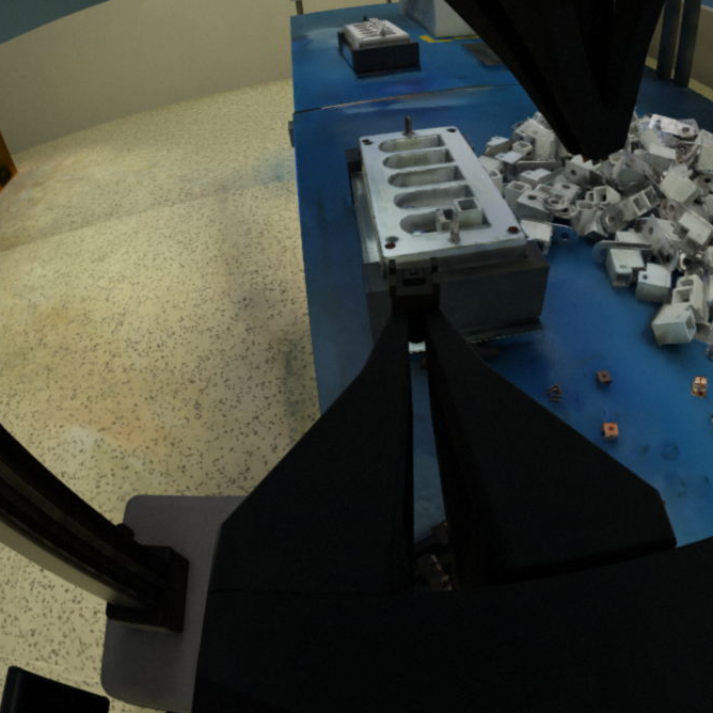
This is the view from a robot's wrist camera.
nearest pick (the black plunger @ column 411, row 284, point column 573, row 241) = the black plunger @ column 411, row 284
the jig @ column 387, row 61 distance to camera = 624mm
point column 21, row 621 camera range = 957mm
point column 384, row 184 range from camera = 294mm
farthest of point column 663, row 684 and point column 93, row 317 = point column 93, row 317
